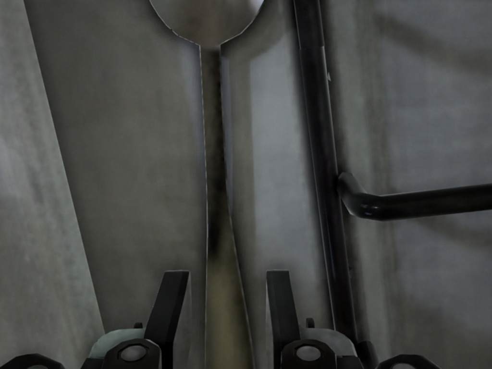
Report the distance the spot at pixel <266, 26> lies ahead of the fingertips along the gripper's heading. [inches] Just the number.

0.9

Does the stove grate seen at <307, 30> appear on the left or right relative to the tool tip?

right

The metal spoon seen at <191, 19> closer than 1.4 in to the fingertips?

nope

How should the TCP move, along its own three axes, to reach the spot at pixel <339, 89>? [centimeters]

right by 3.4 / up by 5.6 / forward by 2.9

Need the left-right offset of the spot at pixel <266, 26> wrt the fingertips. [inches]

right by 0.4

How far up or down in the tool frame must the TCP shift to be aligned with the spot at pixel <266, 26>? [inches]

up by 3.0

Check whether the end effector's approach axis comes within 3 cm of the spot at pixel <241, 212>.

yep

